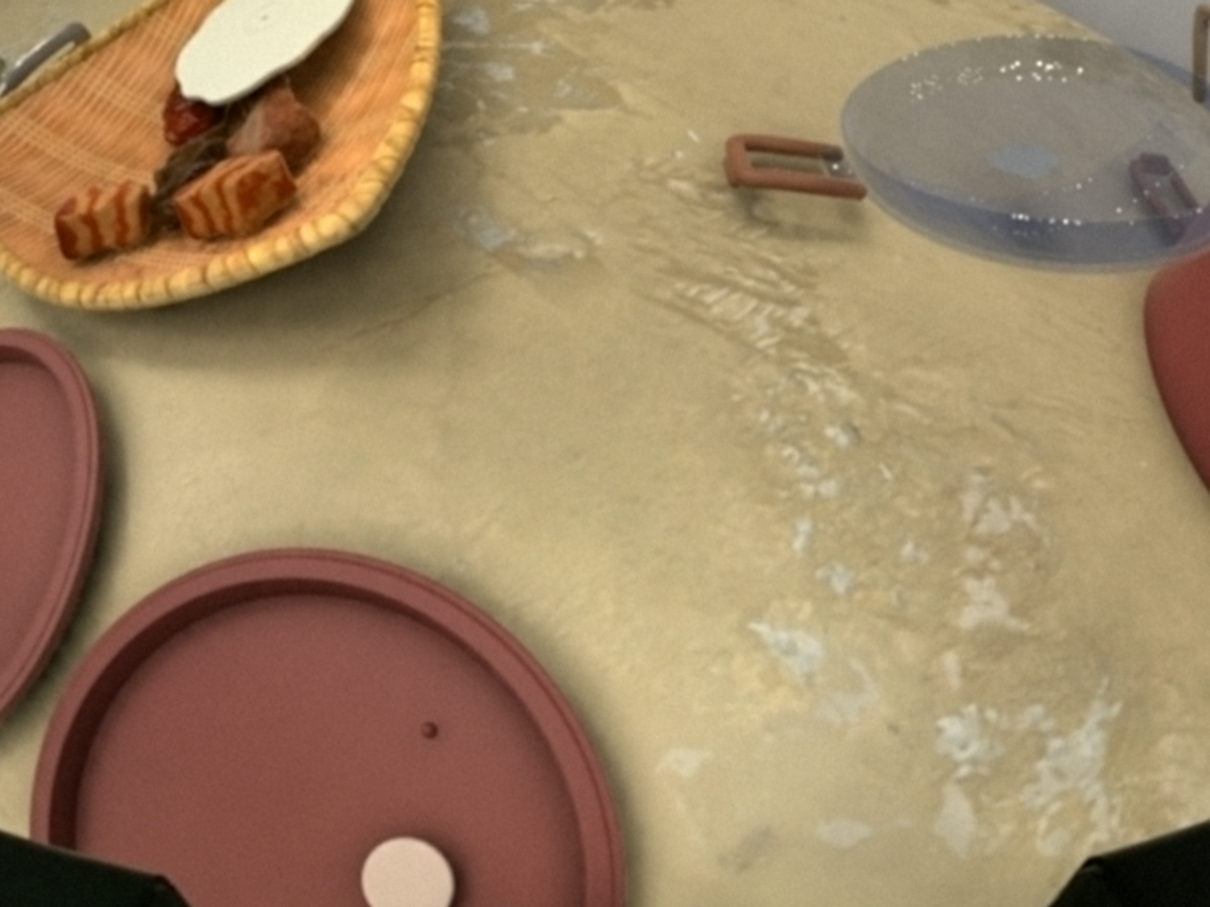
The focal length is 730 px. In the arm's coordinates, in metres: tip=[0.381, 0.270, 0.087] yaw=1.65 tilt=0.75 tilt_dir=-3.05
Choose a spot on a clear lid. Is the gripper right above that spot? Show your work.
Clear lid: pixel (1157, 169)
Going straight down, the gripper lands at: (592, 887)
Offset right in the image: about 0.181 m
Offset up in the image: about 0.179 m
Image right, in the arm's axes = (cos(yaw), sin(yaw)) = (cos(1.65), sin(1.65)) = (-0.079, 0.997)
Image up, in the arm's axes = (-sin(yaw), cos(yaw)) = (-0.997, -0.079)
Move = offset right * image right + offset up * image up = 0.181 * (-0.079, 0.997) + 0.179 * (-0.997, -0.079) = (-0.193, 0.166) m
New position = tip + move = (0.381, 0.270) + (-0.193, 0.166) = (0.188, 0.436) m
Distance to move = sqrt((-0.193)^2 + 0.166^2) = 0.255 m
Lined up (within 0.02 m)? 0.255 >= 0.02, so no
